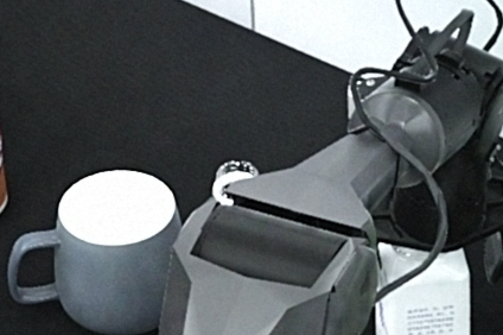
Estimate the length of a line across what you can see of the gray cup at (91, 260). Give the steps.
Actual span: about 10.7 cm
Edge pixels: (77, 323), (112, 172)
Span in the image = sqrt((112 - 77)^2 + (323 - 172)^2) = 155 px
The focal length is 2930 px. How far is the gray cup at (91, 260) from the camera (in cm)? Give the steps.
Distance = focal length * actual span / span in the image = 2930 * 10.7 / 155 = 202.3 cm
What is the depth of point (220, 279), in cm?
150.7
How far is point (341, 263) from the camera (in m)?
1.501
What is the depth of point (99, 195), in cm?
203.7
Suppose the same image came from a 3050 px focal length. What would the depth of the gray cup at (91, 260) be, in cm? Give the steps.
Distance = focal length * actual span / span in the image = 3050 * 10.7 / 155 = 210.5 cm
